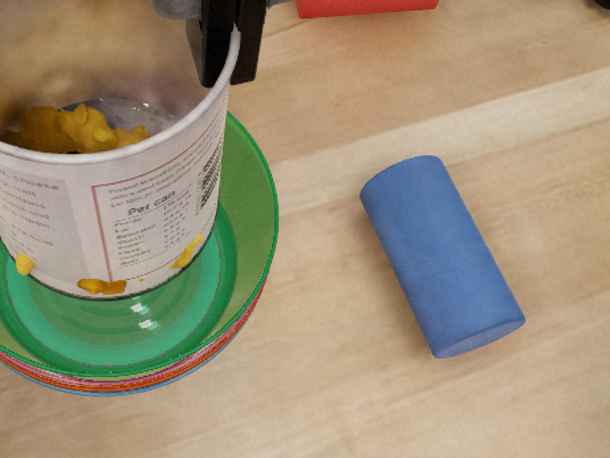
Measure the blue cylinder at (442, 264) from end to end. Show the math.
Physical size ~ 8.0 cm
Edge pixels: (393, 164), (483, 346)
Size in pixels = sqrt((483 - 393)**2 + (346 - 164)**2) = 203 px
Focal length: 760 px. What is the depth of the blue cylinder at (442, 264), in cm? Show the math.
Distance = focal length * physical size / size in pixels = 760 * 8.0 / 203 = 30.0 cm
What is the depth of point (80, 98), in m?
0.266
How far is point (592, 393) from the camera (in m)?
0.312
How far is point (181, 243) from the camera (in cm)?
22.4
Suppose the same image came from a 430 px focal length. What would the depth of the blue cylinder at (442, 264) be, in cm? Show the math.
Distance = focal length * physical size / size in pixels = 430 * 8.0 / 203 = 16.9 cm
